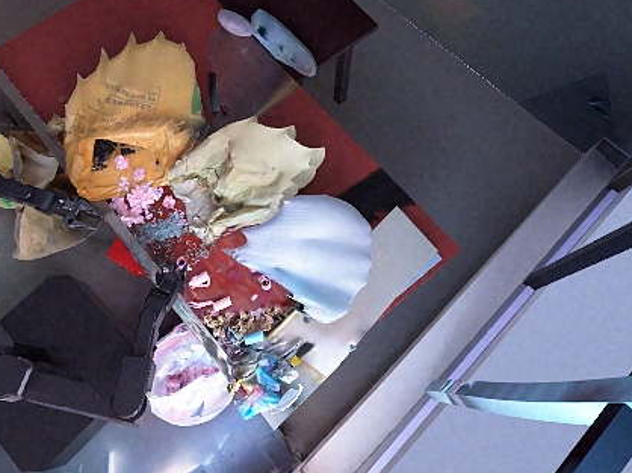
the orange sack located at <124, 112> observed depth: 1.91 m
camera range to the surface at <0, 434>: 2.16 m
the white sack located at <309, 254> range from camera: 1.65 m
range to the surface at <11, 411>: 2.18 m
distance camera to the surface at <79, 443>: 2.25 m
the surface at <334, 298>-to-surface at <154, 61> depth gap: 0.34 m
range to the surface at <336, 11>: 2.21 m
the surface at <262, 207> depth value: 1.84 m
